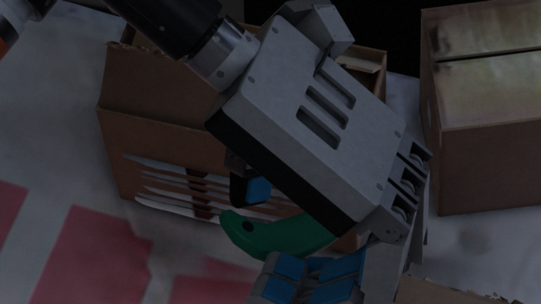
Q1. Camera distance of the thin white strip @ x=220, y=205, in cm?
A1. 158 centimetres

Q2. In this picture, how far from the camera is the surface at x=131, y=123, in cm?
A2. 151 centimetres

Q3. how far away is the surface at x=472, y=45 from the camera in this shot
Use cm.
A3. 151 centimetres

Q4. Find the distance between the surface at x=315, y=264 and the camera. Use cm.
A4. 131 centimetres

